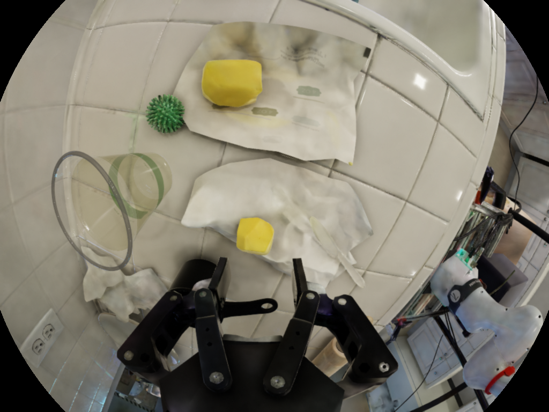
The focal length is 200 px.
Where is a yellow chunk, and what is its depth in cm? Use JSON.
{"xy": [261, 236], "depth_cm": 18.2}
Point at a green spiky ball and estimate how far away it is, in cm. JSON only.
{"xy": [158, 117], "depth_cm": 14.9}
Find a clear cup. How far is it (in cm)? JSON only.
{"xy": [95, 195], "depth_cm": 14.1}
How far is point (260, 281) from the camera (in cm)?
25.9
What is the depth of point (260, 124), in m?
0.17
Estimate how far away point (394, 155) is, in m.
0.19
